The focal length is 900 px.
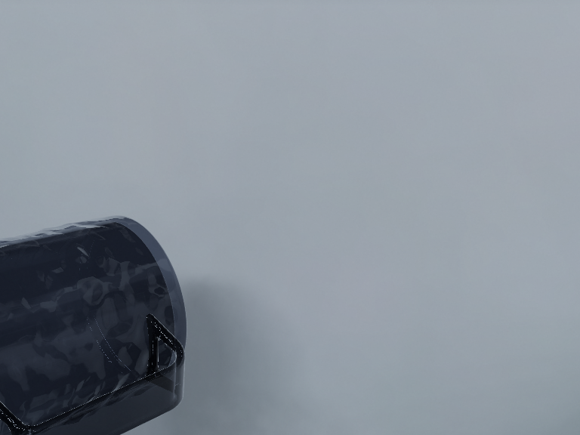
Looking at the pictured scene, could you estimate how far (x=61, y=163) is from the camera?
0.477 m

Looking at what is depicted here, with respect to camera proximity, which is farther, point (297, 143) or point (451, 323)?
point (297, 143)

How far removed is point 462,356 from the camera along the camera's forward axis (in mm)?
357

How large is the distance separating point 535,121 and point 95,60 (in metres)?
0.230

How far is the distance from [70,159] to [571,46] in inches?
10.41

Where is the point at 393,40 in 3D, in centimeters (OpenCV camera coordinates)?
(4.2, -7.2, 36.4)

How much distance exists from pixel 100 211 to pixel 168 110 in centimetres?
6.9

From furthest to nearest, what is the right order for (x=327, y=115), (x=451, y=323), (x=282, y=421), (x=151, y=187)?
(x=151, y=187) → (x=282, y=421) → (x=327, y=115) → (x=451, y=323)

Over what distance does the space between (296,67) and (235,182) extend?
6.1 cm

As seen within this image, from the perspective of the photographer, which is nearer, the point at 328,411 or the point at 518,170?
the point at 518,170

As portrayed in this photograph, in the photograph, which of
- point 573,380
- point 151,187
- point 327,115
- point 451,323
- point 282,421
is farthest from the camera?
point 151,187

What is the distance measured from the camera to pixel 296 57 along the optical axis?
1.282ft

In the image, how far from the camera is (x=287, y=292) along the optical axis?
40.3 cm

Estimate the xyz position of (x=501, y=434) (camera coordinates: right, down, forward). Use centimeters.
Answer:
(8.3, 8.5, 35.1)

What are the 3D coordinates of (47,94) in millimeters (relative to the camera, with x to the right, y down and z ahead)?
(-127, -64, 479)

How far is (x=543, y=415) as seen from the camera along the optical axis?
34.0 cm

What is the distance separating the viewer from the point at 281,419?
410 millimetres

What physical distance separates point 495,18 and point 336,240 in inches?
4.46

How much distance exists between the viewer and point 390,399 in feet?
1.238

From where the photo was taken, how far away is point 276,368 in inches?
16.12

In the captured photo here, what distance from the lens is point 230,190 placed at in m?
0.416

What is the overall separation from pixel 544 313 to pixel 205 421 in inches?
7.06
